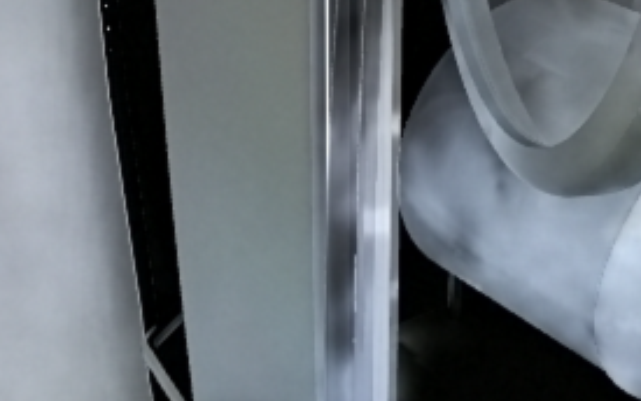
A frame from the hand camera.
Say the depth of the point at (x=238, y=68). 8.0 inches or so.
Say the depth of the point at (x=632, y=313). 8.9 inches or so.
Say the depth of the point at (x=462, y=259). 10.8 inches or so.
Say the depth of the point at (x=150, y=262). 12.5 inches or so.
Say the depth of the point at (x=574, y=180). 6.9 inches or so.
